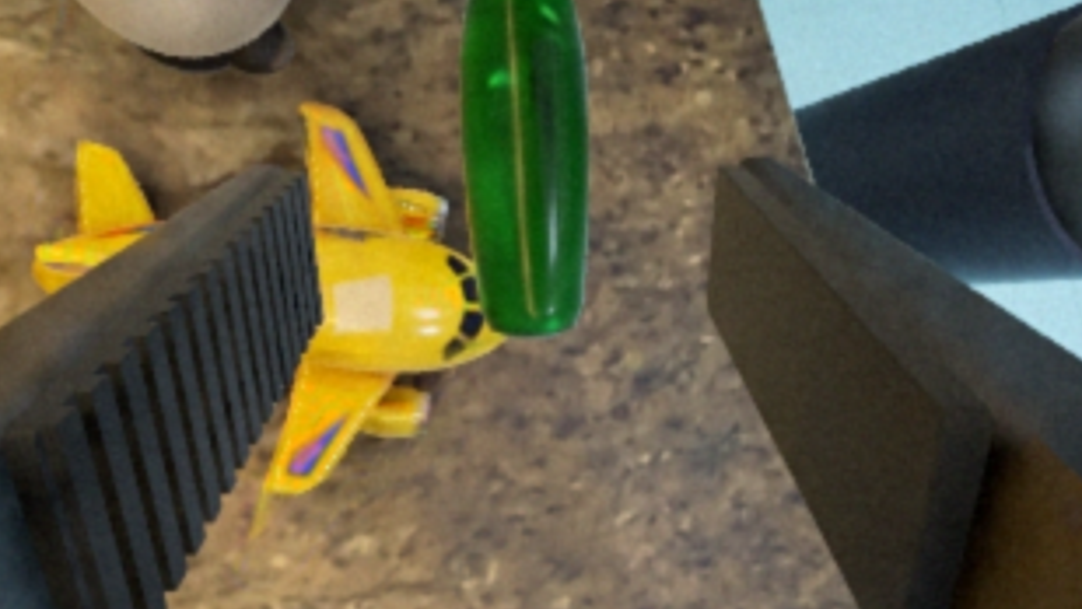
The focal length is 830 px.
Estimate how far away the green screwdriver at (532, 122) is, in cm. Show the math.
True size ≈ 2.2 cm
Edge pixels: (459, 122), (587, 122)
Apparent size = 587 − 459 = 128 px
Distance = focal length × true size ÷ apparent size = 830 × 2.2 ÷ 128 = 14.3 cm
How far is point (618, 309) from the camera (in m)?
0.31
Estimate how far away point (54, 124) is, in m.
0.24
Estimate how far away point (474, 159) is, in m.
0.14
